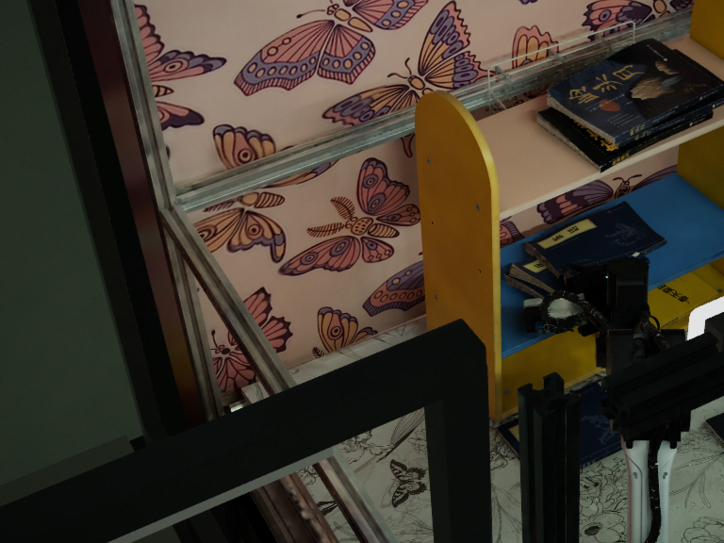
How far is the dark blue book near <578, 247> from me, looking through this camera? Reply in plain English. That's 7.0 ft.
How far is the spot at pixel <478, 306> from me, looking through this camera? Reply in plain English. That's 6.6 ft.
How far is the spot at pixel <591, 293> from me, looking through this camera? Reply in plain English. That's 6.5 ft.
How far is the black book near <563, 128> from me, looking through this camera? Reply in plain English. That's 6.4 ft.
